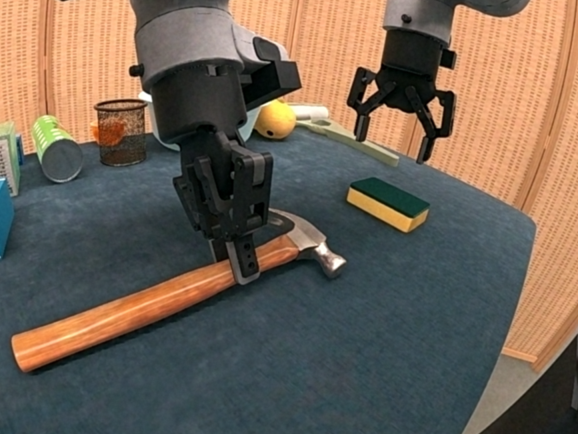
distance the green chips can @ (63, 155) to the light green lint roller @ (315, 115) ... 0.723 m.
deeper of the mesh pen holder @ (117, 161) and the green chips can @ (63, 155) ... The mesh pen holder.
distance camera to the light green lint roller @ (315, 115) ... 0.937 m.
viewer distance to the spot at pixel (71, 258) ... 0.265 m.
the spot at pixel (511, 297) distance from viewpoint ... 0.324 m.
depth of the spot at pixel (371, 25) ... 1.045 m.
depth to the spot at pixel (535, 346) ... 1.045 m.
